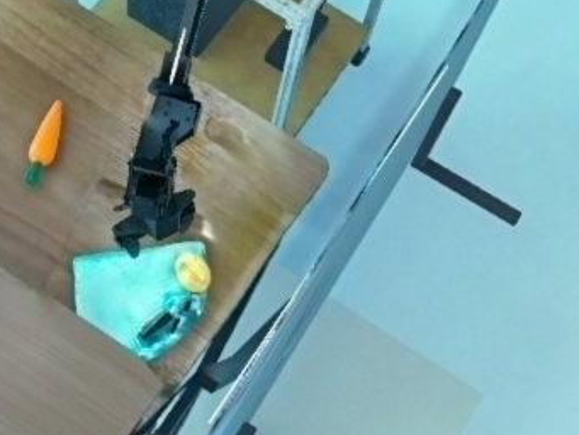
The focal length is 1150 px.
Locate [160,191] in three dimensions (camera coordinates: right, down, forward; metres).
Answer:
(-0.136, -0.028, 1.226)

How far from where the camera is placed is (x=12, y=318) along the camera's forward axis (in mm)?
1228

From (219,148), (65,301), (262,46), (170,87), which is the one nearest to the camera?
(170,87)

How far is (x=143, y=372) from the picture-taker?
1.22 meters

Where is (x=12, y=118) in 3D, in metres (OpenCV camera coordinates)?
(-0.346, -0.125, 1.463)

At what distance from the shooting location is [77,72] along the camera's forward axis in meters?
1.50

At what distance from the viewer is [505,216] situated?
2270mm

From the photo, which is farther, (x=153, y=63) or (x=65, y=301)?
(x=153, y=63)

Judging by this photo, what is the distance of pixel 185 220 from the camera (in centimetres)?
133.1

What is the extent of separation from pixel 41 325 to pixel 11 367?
52 mm

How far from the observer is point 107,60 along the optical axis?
4.949ft

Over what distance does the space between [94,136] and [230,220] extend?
20.2 cm

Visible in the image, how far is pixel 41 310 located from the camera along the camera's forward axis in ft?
4.05

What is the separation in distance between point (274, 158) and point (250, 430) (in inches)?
19.40

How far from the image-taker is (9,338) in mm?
1219

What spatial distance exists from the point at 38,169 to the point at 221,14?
0.79 m

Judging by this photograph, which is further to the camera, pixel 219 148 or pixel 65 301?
pixel 219 148
